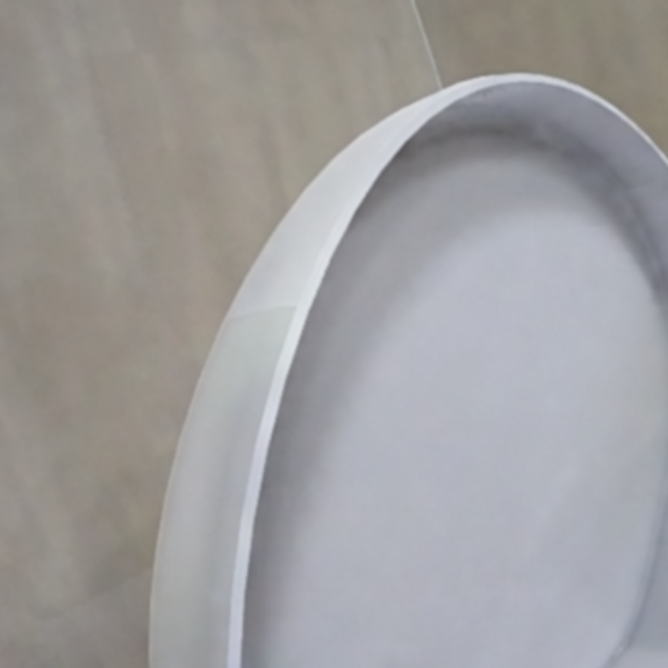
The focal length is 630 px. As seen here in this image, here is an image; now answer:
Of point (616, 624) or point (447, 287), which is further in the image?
point (616, 624)

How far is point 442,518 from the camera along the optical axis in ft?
0.808

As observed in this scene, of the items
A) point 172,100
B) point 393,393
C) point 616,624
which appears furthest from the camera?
point 172,100

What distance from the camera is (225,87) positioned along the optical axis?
22.99 inches

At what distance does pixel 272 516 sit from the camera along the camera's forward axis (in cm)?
18.8

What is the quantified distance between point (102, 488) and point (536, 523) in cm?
36.9

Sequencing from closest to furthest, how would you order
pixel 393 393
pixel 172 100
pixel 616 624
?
pixel 393 393, pixel 616 624, pixel 172 100

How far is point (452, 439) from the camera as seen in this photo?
9.71 inches

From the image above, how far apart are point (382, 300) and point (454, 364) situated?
0.157ft

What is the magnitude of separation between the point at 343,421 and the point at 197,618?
89 millimetres

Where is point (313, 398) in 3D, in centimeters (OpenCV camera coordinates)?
(-0.6, 2.0, 19.7)

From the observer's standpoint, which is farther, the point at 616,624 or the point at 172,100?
the point at 172,100

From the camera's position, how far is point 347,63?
686 millimetres

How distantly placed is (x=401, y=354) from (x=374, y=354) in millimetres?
14

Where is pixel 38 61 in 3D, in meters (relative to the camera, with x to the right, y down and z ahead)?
(-0.249, -0.242, 0.466)

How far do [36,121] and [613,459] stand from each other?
50.3cm

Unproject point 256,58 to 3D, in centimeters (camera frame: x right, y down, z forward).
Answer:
(-7.5, -28.9, 60.7)

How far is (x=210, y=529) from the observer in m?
0.135

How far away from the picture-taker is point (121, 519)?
51.4 cm

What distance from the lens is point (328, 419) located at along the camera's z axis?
20.2 cm

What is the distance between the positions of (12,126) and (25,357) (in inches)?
7.72

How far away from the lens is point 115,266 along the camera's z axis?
20.26 inches
